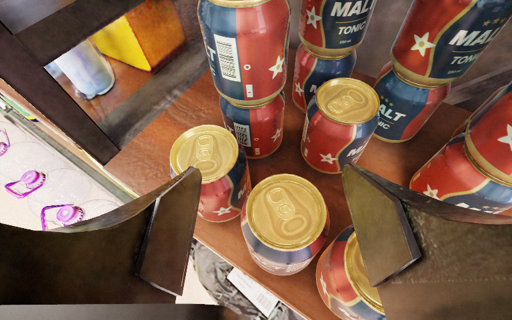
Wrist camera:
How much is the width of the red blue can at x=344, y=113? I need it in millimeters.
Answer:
62 millimeters
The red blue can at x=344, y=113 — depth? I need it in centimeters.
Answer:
22 centimeters
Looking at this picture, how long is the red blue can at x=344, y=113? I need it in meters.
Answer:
0.10 meters
